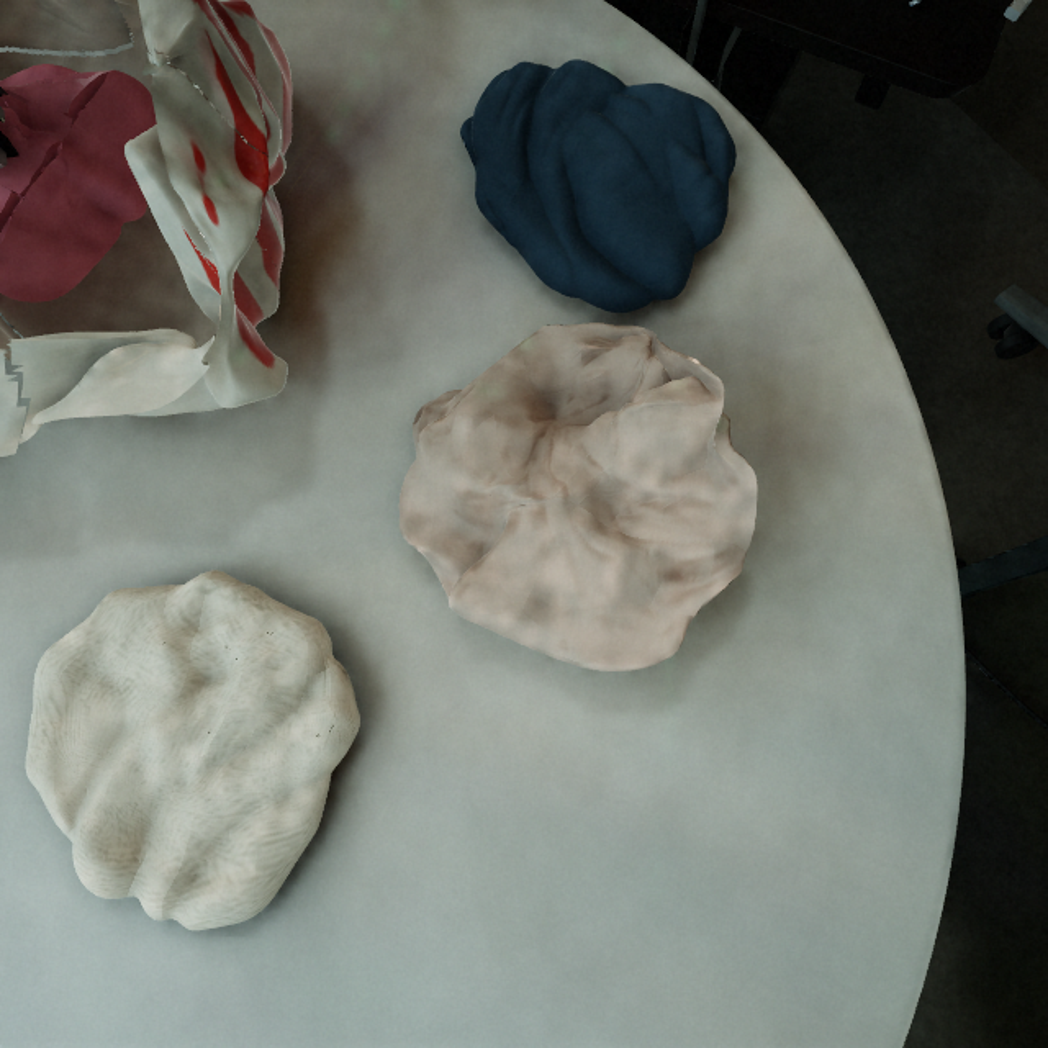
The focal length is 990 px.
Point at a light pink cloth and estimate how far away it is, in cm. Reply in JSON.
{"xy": [557, 438], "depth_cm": 51.0}
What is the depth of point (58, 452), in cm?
55.5
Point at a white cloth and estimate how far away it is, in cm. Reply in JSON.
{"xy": [184, 796], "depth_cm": 47.5}
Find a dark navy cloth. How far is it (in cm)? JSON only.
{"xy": [659, 164], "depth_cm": 57.8}
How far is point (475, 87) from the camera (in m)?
0.63
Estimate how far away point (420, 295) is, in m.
0.58
